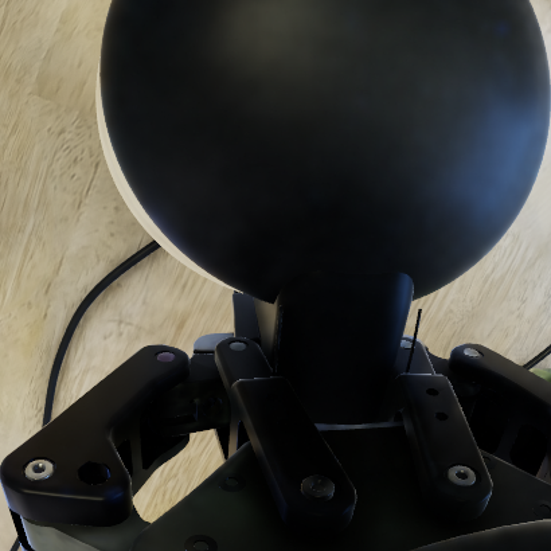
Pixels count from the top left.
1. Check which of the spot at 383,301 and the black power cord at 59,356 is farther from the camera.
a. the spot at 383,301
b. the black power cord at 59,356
b.
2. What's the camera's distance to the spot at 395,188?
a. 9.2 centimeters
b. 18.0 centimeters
a.
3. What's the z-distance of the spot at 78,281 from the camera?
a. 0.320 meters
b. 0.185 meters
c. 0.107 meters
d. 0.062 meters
a.
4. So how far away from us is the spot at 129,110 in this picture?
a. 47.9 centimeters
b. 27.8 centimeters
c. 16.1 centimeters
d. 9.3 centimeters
d.
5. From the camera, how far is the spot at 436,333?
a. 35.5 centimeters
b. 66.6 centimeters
a.
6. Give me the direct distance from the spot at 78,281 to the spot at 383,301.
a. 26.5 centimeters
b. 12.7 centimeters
a.
